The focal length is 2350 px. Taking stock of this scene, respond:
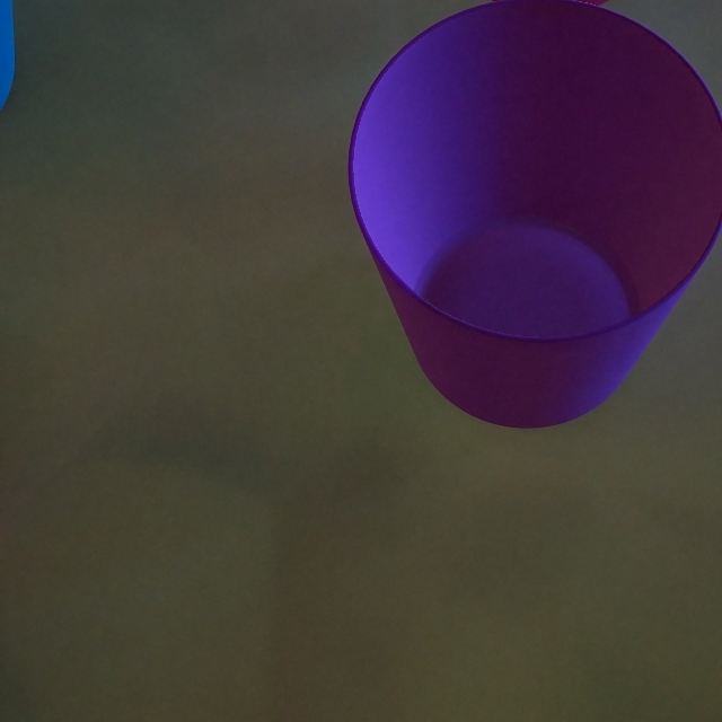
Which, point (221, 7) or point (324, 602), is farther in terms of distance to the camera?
point (221, 7)

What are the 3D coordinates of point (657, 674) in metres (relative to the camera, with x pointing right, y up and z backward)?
(0.065, -0.068, -0.513)

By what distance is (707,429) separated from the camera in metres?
0.534

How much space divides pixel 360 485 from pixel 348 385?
24mm

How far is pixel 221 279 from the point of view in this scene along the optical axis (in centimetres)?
55.1

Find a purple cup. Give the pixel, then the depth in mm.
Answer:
(511, 132), 523 mm

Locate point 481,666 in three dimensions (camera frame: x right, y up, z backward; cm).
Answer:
(2.6, -6.7, -51.5)

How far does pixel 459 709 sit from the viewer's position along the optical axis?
0.512 meters

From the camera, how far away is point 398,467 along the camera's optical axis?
1.747 feet

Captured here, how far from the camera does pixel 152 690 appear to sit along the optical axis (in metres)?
0.515

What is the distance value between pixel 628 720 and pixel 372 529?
71 mm

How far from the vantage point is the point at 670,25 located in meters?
0.572

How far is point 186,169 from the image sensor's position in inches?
22.11

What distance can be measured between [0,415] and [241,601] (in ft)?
0.236

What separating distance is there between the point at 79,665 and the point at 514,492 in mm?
104

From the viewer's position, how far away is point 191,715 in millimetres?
513

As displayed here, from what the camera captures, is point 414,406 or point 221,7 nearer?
point 414,406
